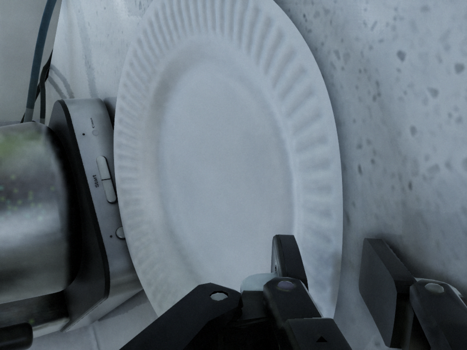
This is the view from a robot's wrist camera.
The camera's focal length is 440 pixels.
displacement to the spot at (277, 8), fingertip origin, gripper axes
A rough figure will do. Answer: left by 1 cm, then up by 9 cm, then forward by 3 cm
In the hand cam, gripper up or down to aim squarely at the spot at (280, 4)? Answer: up
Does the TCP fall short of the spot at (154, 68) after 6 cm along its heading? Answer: yep
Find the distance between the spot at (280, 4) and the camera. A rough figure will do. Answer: 19 cm
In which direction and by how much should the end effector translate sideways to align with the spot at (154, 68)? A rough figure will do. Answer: left by 8 cm
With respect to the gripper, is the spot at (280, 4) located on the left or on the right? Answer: left
